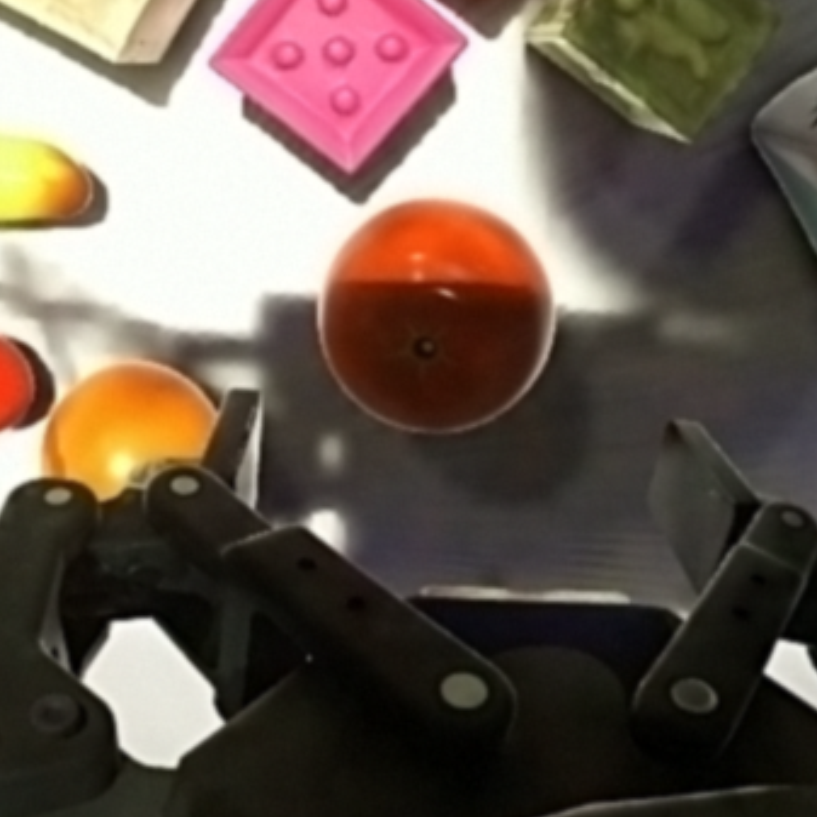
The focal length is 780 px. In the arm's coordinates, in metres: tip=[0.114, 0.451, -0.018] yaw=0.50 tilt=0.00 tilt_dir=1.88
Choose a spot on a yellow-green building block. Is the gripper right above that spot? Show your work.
Yellow-green building block: at (646, 42)
Spot straight below the gripper: (438, 340)
Gap right in the image: about 0.055 m
Gap up in the image: about 0.091 m
Image right, in the arm's axes = (cos(yaw), sin(yaw)) = (cos(0.50), sin(0.50)) = (0.878, 0.479)
Image up, in the arm's axes = (-sin(yaw), cos(yaw)) = (-0.479, 0.878)
Move = gap right * image right + gap up * image up = 0.055 * (0.878, 0.479) + 0.091 * (-0.479, 0.878) = (0.005, 0.106) m
New position = tip + move = (0.114, 0.451) + (0.005, 0.106) = (0.119, 0.557) m
Distance to move = sqrt(0.005^2 + 0.106^2) = 0.106 m
Lined up (within 0.02 m)? 0.106 >= 0.02, so no
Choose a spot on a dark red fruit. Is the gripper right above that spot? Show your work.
Dark red fruit: at (408, 350)
Spot straight below the gripper: (438, 340)
Gap right in the image: about -0.008 m
Gap up in the image: about -0.005 m
Image right, in the arm's axes = (cos(yaw), sin(yaw)) = (cos(0.50), sin(0.50)) = (0.878, 0.479)
Image up, in the arm's axes = (-sin(yaw), cos(yaw)) = (-0.479, 0.878)
Move = gap right * image right + gap up * image up = -0.008 * (0.878, 0.479) + (-0.005) * (-0.479, 0.878) = (-0.005, -0.008) m
New position = tip + move = (0.114, 0.451) + (-0.005, -0.008) = (0.109, 0.443) m
Distance to move = sqrt((-0.005)^2 + (-0.008)^2) = 0.009 m
Lined up (within 0.02 m)? 0.009 < 0.02, so yes
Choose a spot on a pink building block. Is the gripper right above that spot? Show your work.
Pink building block: at (323, 18)
Spot straight below the gripper: (438, 340)
Gap right in the image: about -0.038 m
Gap up in the image: about 0.087 m
Image right, in the arm's axes = (cos(yaw), sin(yaw)) = (cos(0.50), sin(0.50)) = (0.878, 0.479)
Image up, in the arm's axes = (-sin(yaw), cos(yaw)) = (-0.479, 0.878)
Move = gap right * image right + gap up * image up = -0.038 * (0.878, 0.479) + 0.087 * (-0.479, 0.878) = (-0.075, 0.058) m
New position = tip + move = (0.114, 0.451) + (-0.075, 0.058) = (0.039, 0.509) m
Distance to move = sqrt((-0.075)^2 + 0.058^2) = 0.095 m
Lined up (within 0.02 m)? 0.095 >= 0.02, so no
